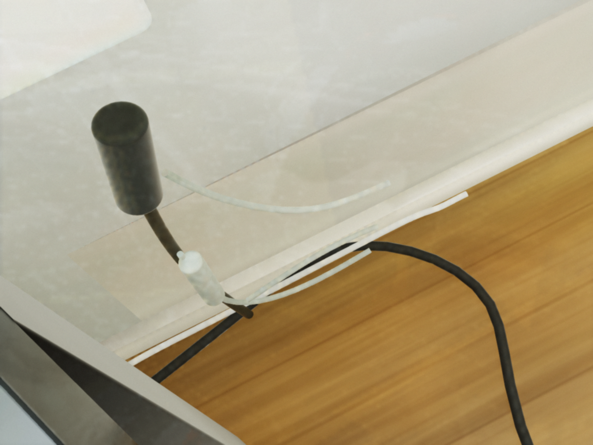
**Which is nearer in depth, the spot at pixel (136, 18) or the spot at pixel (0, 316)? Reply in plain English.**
Between the spot at pixel (136, 18) and the spot at pixel (0, 316), the lens is nearest to the spot at pixel (0, 316).

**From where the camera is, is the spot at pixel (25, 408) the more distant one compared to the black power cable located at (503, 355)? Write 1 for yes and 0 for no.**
0

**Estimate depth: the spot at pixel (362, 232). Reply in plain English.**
Seen from the camera, the spot at pixel (362, 232) lies at a depth of 0.526 meters.

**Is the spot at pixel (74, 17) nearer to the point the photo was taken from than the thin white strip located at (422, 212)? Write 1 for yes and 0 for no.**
1

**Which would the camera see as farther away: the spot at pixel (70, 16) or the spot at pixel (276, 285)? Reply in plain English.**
Of the spot at pixel (70, 16) and the spot at pixel (276, 285), the more remote from the camera is the spot at pixel (276, 285).

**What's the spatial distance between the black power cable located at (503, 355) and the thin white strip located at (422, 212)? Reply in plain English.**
From the black power cable located at (503, 355) to the thin white strip located at (422, 212) it is 0.134 meters.

